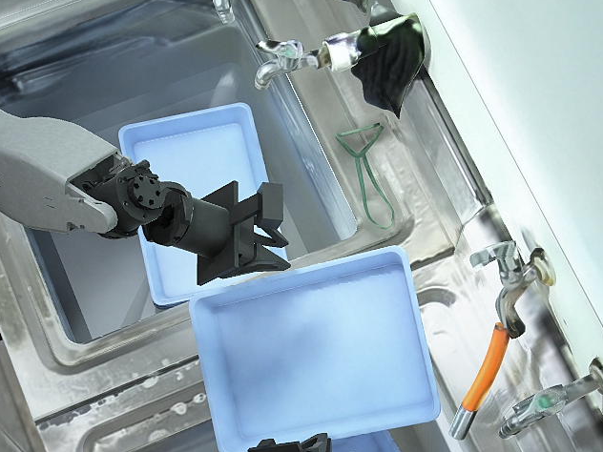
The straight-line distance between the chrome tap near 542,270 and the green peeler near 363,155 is 0.4 metres.
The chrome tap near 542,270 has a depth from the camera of 1.7 metres.
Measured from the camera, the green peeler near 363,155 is 2.0 metres away.
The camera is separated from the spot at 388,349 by 1.8 metres.
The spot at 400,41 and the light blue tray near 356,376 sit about 0.4 metres from each other.
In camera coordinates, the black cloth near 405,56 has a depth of 1.8 metres.
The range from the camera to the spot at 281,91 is 2.1 metres.
